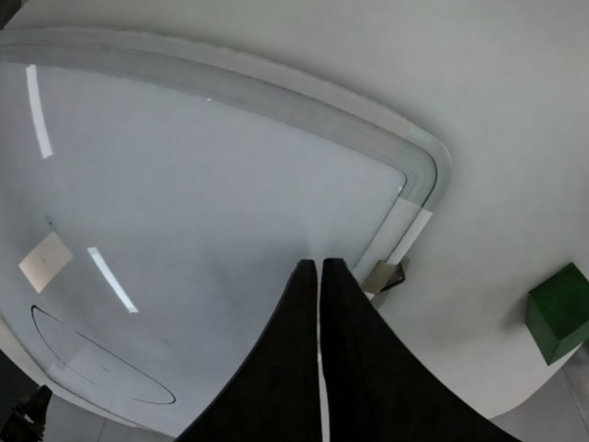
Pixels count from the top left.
<question>Would a 0.8 inches advance of the TCP along its approach vector fall short of the spot at column 58, row 352?</question>
<answer>yes</answer>
<question>left/right + up/down from the gripper axis to the spot at column 58, row 352
I need it in inches. Reply in plain English.</question>
<answer>Translate 11.2 inches to the left and 6.5 inches down.</answer>
<question>The green cube @ column 558, row 325, left or right of the fingertips, and how much (inches)? Reply in plain English.</question>
<answer>Roughly 6.5 inches to the right.</answer>
<question>Looking down the gripper's axis, how far ahead of the tips is the spot at column 342, row 216 (inches)? Reply in plain English.</question>
<answer>Around 1.1 inches to go.</answer>
<question>how far do my fingers have to go to hit the spot at column 232, row 146, each way
I need it in inches. Reply in plain English.</question>
<answer>It's 1.1 inches to the left, 1.5 inches up and 1.1 inches forward.</answer>
<question>what depth is the green cube @ column 558, row 325 at
I need it in inches. Reply in plain English.</question>
<answer>Its depth is about 4.5 inches.</answer>
<question>In this wrist-cam shot, should you move up or down to point straight at the green cube @ column 558, row 325? Reply in plain English.</question>
<answer>Down from the camera's view.</answer>
